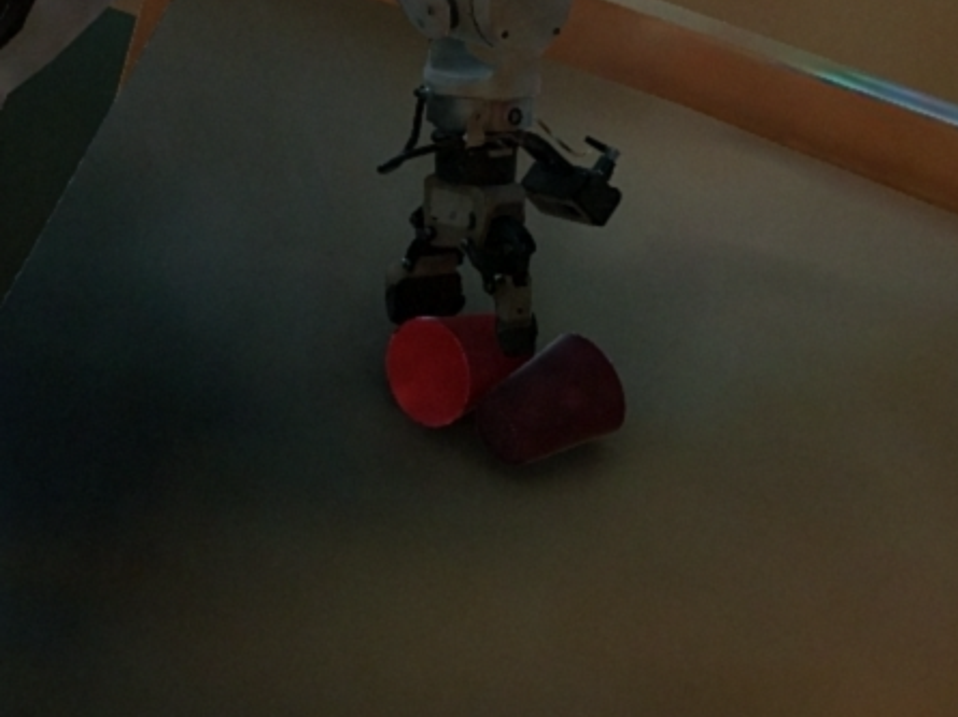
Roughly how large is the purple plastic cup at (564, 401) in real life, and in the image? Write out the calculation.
Real size ≈ 10.4 cm
Edges: (495, 456), (612, 364)
Size in the image = sqrt((612 - 495)^2 + (456 - 364)^2) = 149 px
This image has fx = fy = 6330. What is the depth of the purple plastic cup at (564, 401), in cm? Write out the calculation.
Distance from the camera = focal length * real size / size in the image = 6330 * 10.4 / 149 = 441.8 cm
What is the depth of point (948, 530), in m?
4.488
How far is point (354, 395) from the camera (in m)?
4.422
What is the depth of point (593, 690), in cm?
424.9
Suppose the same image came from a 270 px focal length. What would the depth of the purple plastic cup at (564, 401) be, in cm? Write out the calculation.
Distance from the camera = focal length * real size / size in the image = 270 * 10.4 / 149 = 18.8 cm
